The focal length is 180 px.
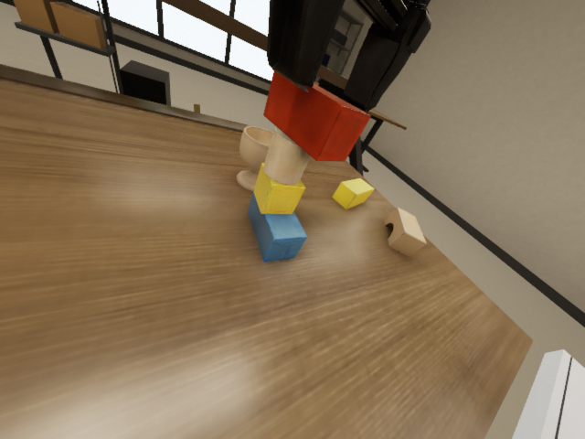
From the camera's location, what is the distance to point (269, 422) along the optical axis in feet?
0.287

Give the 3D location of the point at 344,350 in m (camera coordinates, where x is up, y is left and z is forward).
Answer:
(-0.089, -0.035, 0.124)

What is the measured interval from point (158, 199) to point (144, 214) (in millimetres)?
19

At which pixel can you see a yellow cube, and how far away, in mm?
(273,197), 136 mm

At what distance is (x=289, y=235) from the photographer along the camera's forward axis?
14.0 centimetres

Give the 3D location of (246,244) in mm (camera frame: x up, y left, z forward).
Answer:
(-22, 39, 157)

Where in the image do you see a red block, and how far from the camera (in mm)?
(321, 115), 96 mm

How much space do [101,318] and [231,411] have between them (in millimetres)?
79

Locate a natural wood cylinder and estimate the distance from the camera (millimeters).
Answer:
[291, 168], 125 millimeters

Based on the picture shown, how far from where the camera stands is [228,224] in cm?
16.5

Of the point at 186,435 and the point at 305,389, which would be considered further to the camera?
the point at 305,389

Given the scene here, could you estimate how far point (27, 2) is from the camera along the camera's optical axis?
83.5 cm

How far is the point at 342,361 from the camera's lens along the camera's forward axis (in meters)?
0.119

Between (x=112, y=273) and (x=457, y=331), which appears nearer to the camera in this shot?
(x=112, y=273)

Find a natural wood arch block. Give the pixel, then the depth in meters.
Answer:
[408,240], 0.222 meters

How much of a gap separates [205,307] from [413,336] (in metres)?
0.165

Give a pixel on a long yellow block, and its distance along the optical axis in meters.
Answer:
(346, 198), 0.257 meters

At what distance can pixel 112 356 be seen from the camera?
0.085 meters

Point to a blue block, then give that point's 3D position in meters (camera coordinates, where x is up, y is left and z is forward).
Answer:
(291, 238), at (-0.014, 0.001, 0.139)

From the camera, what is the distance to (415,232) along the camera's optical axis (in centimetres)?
22.6

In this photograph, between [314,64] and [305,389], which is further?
[305,389]

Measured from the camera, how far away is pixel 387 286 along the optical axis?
18.2 cm

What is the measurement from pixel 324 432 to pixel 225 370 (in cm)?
5.9
